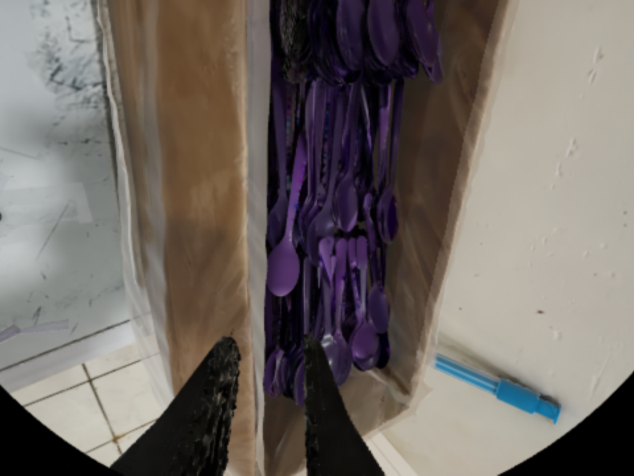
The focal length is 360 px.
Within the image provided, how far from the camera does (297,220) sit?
1.056ft

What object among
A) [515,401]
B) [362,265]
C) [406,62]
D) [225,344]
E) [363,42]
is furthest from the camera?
[515,401]

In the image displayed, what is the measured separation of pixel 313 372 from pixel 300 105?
0.284 metres

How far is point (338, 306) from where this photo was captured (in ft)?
1.168

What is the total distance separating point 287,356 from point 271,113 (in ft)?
0.773

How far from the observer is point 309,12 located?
0.754ft

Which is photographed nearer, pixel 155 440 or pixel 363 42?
pixel 155 440

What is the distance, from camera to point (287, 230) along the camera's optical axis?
0.323 meters

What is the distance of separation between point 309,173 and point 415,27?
13.4 cm

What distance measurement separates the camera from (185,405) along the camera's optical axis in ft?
0.262

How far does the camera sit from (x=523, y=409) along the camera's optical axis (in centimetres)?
41.6

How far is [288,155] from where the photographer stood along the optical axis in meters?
0.317

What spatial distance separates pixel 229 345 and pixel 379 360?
13.10 inches

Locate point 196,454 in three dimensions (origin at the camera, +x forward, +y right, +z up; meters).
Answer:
(0.075, -0.025, -0.045)

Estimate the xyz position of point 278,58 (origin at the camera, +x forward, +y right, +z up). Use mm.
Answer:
(269, -29, 134)

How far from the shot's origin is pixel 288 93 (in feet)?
0.973

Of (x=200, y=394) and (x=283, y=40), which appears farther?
(x=283, y=40)
